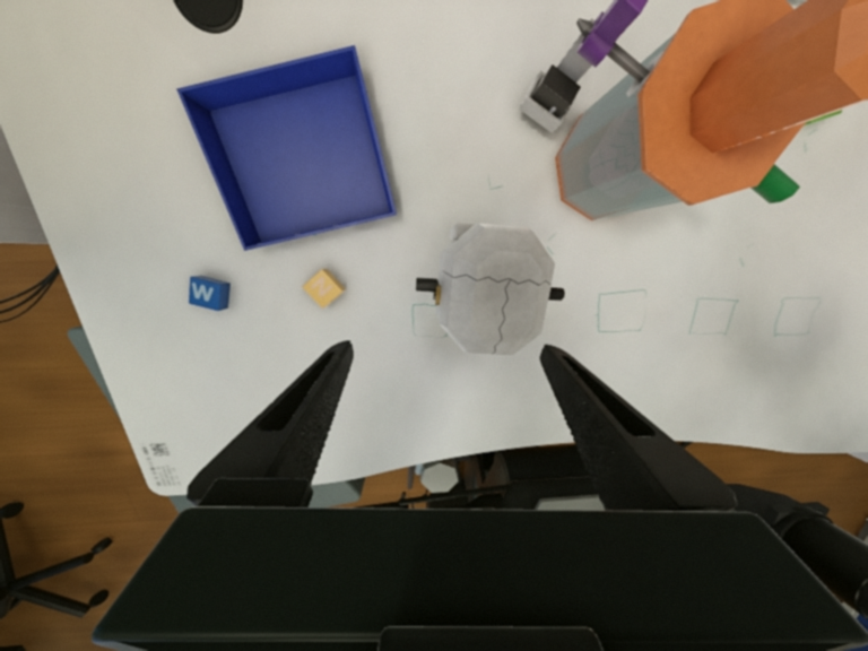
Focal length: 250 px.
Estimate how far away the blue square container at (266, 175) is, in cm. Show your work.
True span ≈ 15.1 cm
Opposite edges: (210, 170), (376, 129)
Span in the image = √((376 − 210)² + (170 − 129)²) = 171 px
Depth = focal length × true span / span in the image = 250 × 15.1 / 171 = 22.1 cm
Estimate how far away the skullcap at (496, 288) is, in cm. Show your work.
True span ≈ 9.2 cm
Opposite edges: (490, 353), (502, 225)
Span in the image = √((502 − 490)² + (353 − 225)²) = 129 px
Depth = focal length × true span / span in the image = 250 × 9.2 / 129 = 17.8 cm
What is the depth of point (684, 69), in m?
0.148
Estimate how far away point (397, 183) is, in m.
0.253
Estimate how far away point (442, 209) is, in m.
0.261
